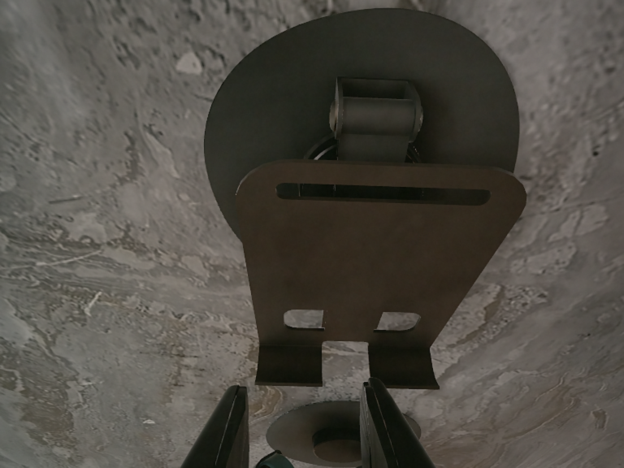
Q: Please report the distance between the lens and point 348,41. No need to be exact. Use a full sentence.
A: The estimated depth of point 348,41 from the camera is 9cm.
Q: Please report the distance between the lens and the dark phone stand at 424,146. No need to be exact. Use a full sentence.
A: The estimated depth of the dark phone stand at 424,146 from the camera is 10cm.
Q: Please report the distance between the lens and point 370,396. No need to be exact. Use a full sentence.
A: The estimated depth of point 370,396 from the camera is 9cm.
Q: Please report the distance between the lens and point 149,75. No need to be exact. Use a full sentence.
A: The estimated depth of point 149,75 from the camera is 9cm.
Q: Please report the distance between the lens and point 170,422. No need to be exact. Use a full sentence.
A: The estimated depth of point 170,422 from the camera is 22cm.
